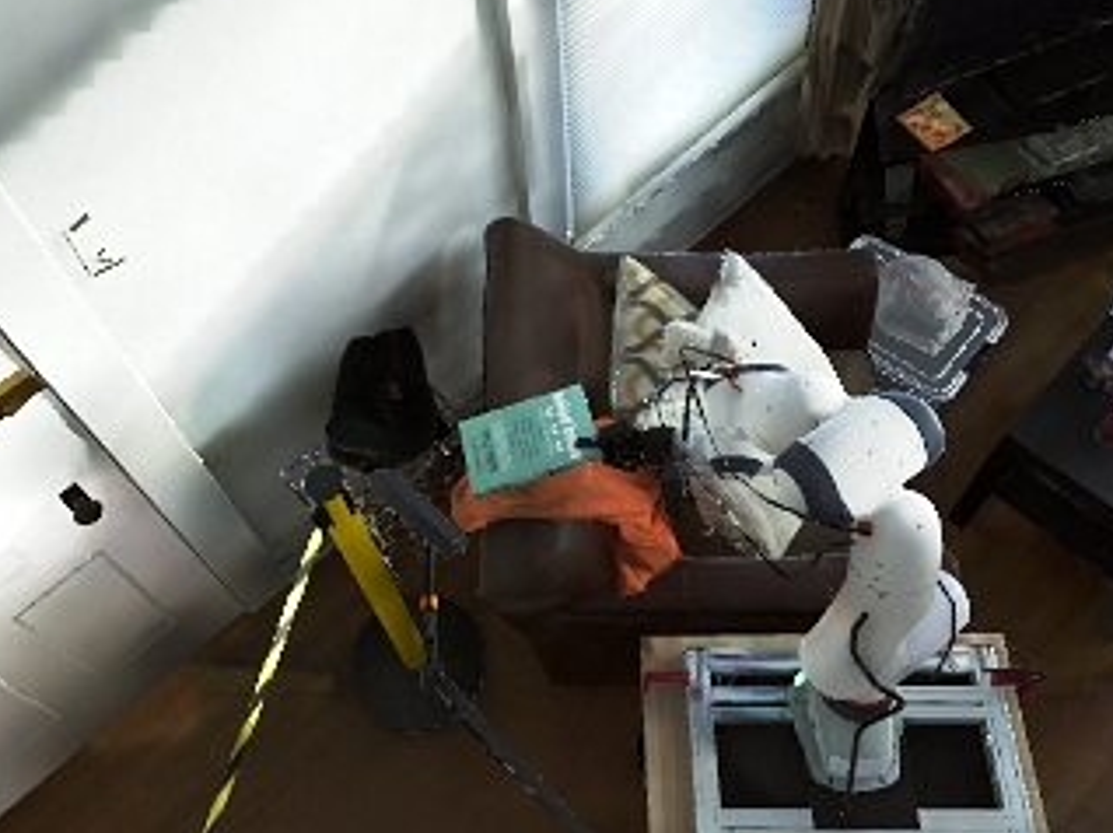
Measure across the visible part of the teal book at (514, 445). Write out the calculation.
Real span ≈ 23.5 cm
Endpoints: (466, 461), (591, 421)
Apparent span = √((591 - 466)² + (461 - 421)²) = 131 px
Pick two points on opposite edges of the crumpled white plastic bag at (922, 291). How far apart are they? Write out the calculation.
Real span ≈ 21.9 cm
Endpoints: (899, 339), (937, 262)
Apparent span = √((937 - 899)² + (339 - 262)²) = 86 px
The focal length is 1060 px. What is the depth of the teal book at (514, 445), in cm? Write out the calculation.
Distance = focal length · real span / apparent span = 1060 · 23.5 / 131 = 190.2 cm
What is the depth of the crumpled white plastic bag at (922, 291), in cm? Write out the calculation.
Distance = focal length · real span / apparent span = 1060 · 21.9 / 86 = 269.9 cm
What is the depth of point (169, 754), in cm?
257.7
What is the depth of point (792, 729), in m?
1.79
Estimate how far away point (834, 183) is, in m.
3.37
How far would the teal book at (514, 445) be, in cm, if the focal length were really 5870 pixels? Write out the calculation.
Distance = focal length · real span / apparent span = 5870 · 23.5 / 131 = 1053.0 cm
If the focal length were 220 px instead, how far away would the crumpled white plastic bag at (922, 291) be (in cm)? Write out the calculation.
Distance = focal length · real span / apparent span = 220 · 21.9 / 86 = 56.0 cm
